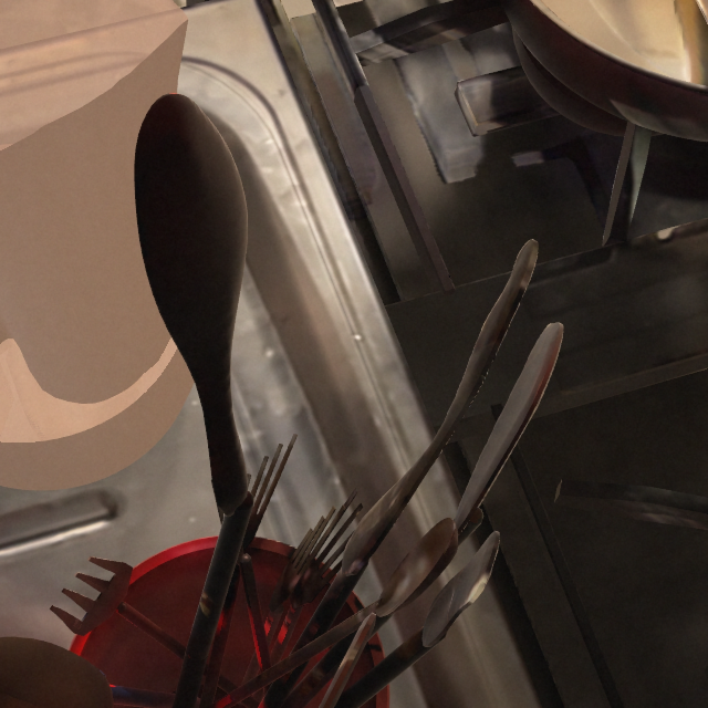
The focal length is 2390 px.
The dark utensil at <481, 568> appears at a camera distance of 0.650 meters.
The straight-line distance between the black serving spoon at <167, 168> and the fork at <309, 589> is 0.202 meters.
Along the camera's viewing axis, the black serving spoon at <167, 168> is 0.623 meters out.
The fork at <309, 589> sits 0.778 meters from the camera.
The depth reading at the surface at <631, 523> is 1.166 meters.
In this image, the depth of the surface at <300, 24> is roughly 1.277 meters.
